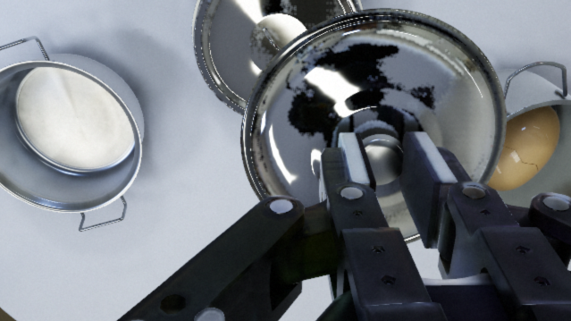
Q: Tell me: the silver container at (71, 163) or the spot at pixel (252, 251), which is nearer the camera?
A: the spot at pixel (252, 251)
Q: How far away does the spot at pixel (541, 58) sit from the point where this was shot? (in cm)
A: 33.1 cm
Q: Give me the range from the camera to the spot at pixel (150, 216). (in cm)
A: 37.5 cm
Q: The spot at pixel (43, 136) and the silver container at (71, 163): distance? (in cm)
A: 2.6 cm
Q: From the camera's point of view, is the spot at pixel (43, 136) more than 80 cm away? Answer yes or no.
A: no
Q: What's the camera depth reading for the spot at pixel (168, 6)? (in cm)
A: 30.6 cm
